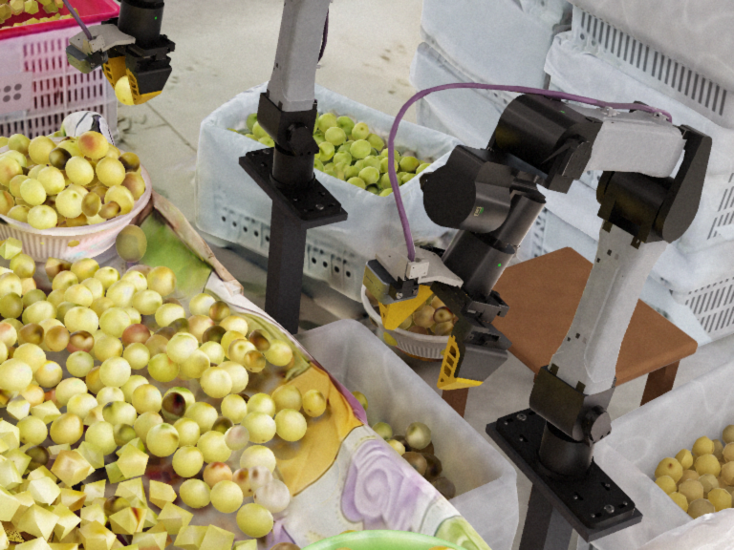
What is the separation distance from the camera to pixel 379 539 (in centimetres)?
143.8

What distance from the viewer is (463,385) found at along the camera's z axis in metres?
1.321

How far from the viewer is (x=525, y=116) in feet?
4.200

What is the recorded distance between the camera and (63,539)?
1462mm

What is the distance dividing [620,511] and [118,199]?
787 millimetres

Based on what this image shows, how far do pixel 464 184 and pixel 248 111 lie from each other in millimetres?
1519

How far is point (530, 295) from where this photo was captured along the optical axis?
2179 millimetres

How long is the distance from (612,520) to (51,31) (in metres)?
1.605

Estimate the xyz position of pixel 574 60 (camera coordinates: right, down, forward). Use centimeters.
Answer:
(35.9, -37.1, 242.2)

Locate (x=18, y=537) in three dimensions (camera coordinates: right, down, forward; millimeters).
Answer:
(-348, 262, 1401)

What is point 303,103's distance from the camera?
6.722ft

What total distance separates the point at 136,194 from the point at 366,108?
83.1 cm

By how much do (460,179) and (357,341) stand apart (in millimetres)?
904

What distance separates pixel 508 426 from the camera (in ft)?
5.670

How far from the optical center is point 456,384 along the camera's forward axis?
1.316 metres

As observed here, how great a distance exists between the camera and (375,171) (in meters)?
2.524

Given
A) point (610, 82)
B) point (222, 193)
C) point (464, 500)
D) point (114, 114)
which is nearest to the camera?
point (464, 500)

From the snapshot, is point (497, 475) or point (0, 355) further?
point (497, 475)

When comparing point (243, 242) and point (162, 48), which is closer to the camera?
point (162, 48)

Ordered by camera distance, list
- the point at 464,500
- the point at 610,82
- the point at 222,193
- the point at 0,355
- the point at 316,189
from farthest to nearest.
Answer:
the point at 222,193 → the point at 610,82 → the point at 316,189 → the point at 464,500 → the point at 0,355

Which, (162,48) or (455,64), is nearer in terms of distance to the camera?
(162,48)

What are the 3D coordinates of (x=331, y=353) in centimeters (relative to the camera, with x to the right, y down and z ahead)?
(-5.4, 11.9, 212.0)

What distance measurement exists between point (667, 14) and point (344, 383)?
78.0 cm
